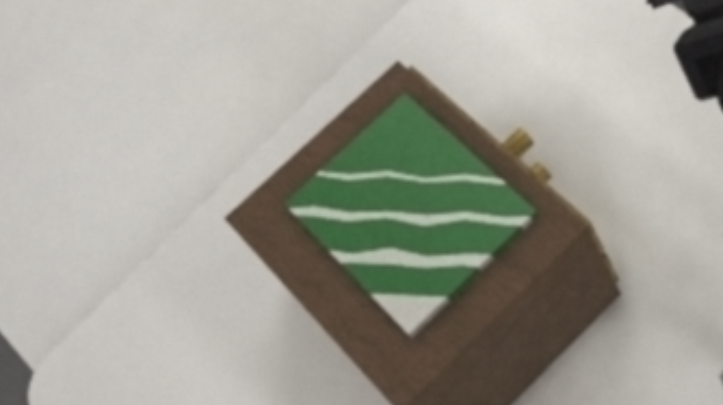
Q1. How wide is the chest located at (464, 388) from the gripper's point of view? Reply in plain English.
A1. Just about 24.6 cm.

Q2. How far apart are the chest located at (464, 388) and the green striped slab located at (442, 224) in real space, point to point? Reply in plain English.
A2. Close to 11.4 cm.

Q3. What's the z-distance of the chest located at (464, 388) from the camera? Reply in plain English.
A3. 92.3 cm from the camera.

